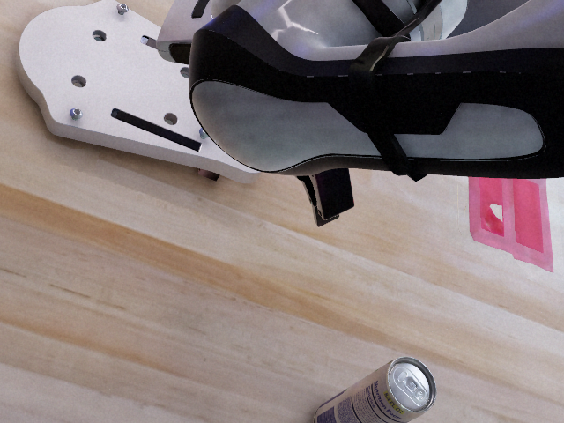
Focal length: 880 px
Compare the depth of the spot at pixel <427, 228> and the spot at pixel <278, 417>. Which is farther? the spot at pixel <427, 228>
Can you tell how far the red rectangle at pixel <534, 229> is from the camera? 1148 millimetres
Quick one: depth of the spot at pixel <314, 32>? 446 millimetres
